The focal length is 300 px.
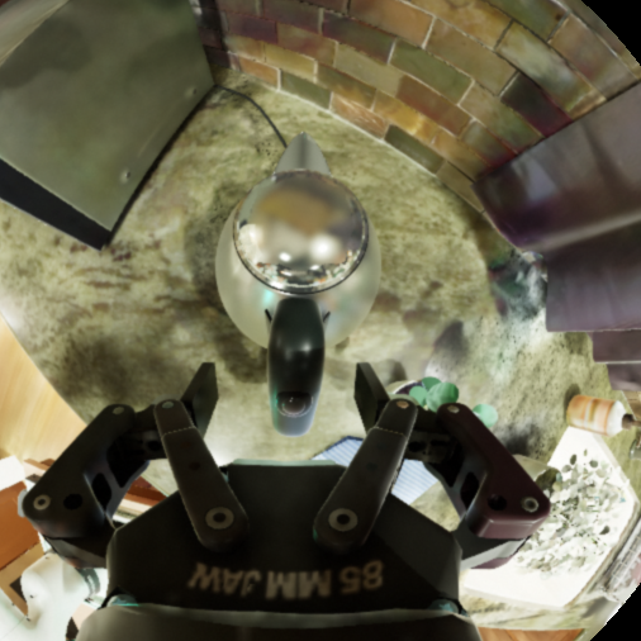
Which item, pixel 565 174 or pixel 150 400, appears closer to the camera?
pixel 565 174

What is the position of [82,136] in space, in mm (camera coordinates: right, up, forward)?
(-260, 213, 217)

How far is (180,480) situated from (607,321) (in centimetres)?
43.2

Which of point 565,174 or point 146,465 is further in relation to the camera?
point 565,174

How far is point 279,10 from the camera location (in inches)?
9.89

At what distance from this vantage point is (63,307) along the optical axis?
1.154ft

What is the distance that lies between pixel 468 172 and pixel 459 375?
29.5cm

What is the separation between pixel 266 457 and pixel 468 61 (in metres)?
0.539

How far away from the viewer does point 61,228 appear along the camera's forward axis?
256 millimetres

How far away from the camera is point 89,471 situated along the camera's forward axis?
0.061 metres

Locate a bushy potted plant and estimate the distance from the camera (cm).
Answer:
[541,473], 30.9 cm

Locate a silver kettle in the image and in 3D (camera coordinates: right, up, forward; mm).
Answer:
(321, 291), at (0, 16, 170)

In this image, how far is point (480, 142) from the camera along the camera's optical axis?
308mm

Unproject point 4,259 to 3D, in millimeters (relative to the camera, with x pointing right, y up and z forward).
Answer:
(-609, 126, 341)

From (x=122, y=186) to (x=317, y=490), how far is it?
1.467 ft

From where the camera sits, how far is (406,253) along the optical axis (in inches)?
16.03

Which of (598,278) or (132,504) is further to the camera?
(132,504)

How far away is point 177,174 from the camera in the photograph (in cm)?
38.7

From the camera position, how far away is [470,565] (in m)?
0.054

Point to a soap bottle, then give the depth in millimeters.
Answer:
(579, 413), 382 millimeters
